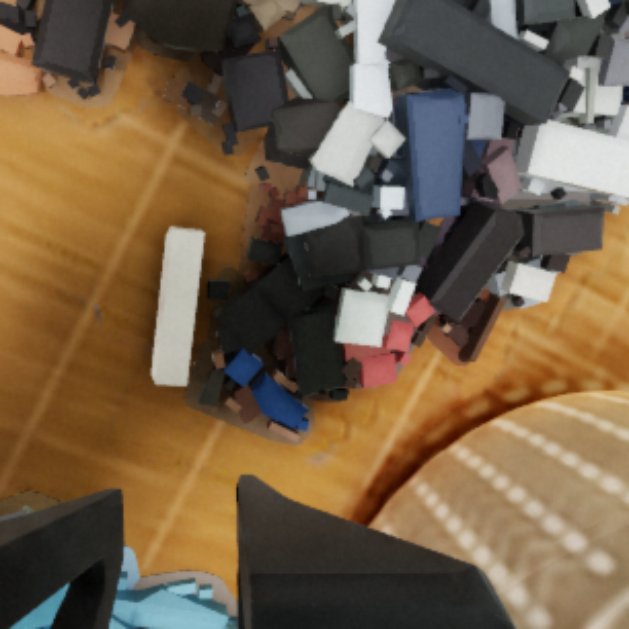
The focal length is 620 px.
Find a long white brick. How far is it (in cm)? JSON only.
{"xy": [177, 272], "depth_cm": 18.9}
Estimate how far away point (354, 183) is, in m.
0.19
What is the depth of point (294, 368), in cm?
20.6
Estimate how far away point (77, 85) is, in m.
0.18
